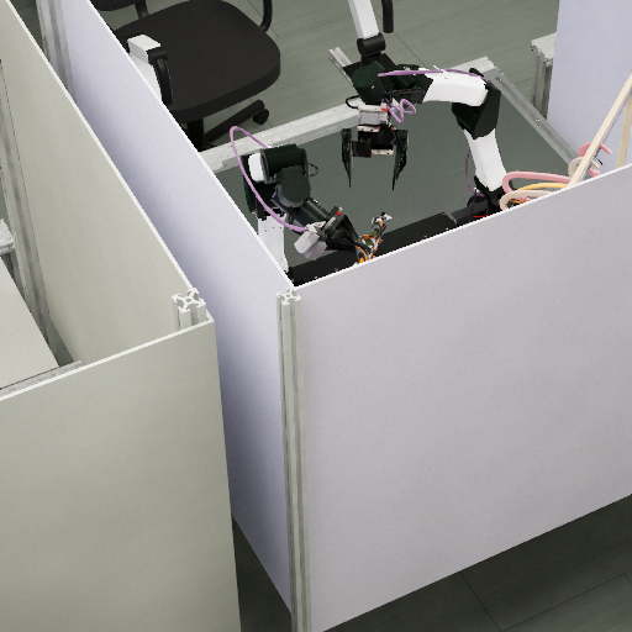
(1) Let me know the depth of the pink hanger at (x=505, y=189). In metres, please. A rough figure will do. Format: JSON
Solution: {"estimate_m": 3.5}
(2) Which one's further back, the wooden clothes rack at (x=594, y=149) or point (x=622, y=35)? Format: JSON
Solution: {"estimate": "point (x=622, y=35)"}
(3) Which one's further back, point (x=32, y=326) or point (x=188, y=291)? Format: JSON
Solution: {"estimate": "point (x=32, y=326)"}
